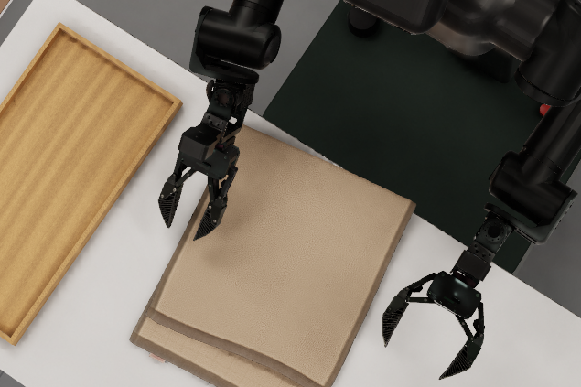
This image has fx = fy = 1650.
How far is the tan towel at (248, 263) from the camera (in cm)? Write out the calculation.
True span ≈ 33.6 cm
Opposite edges: (184, 231), (364, 320)
Span in pixels = √((364 - 184)² + (320 - 231)²) = 201 px
Distance = focal length · true span / span in pixels = 1650 · 33.6 / 201 = 275.8 cm
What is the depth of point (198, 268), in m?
2.753
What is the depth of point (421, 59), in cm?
327.6
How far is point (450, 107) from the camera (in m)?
3.252
